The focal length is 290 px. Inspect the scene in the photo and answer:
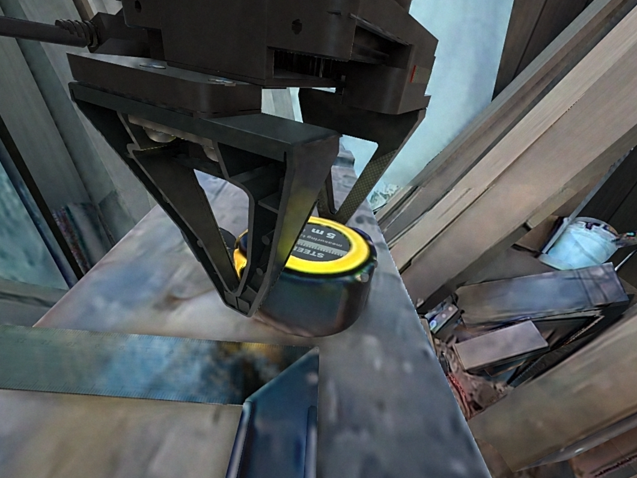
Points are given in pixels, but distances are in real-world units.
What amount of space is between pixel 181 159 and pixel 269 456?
0.304 ft

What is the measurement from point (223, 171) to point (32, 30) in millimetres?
92

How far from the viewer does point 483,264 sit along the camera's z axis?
0.83m

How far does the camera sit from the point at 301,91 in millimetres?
163

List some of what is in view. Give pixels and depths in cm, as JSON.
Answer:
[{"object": "greyish brown offcut", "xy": [476, 360], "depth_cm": 84.8}, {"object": "wooden board", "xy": [615, 105], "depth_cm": 67.8}, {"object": "short grey board", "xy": [556, 285], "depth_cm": 82.8}]

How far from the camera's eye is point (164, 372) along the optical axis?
10.7 cm

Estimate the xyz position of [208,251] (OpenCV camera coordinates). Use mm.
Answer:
(-38, 5, 102)

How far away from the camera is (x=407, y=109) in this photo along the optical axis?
0.11 metres

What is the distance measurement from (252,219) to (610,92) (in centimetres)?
98.9

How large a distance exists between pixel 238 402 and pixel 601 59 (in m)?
1.13

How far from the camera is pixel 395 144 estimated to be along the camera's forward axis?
0.15 m

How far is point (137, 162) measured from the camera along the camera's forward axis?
0.08 m

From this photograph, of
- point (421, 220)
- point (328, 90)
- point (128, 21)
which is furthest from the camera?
point (421, 220)

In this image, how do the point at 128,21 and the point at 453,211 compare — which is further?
the point at 453,211

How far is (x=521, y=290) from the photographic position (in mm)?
875

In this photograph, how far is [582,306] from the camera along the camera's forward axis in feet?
2.51

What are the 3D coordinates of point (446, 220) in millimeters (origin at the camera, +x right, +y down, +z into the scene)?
(401, -55, 924)
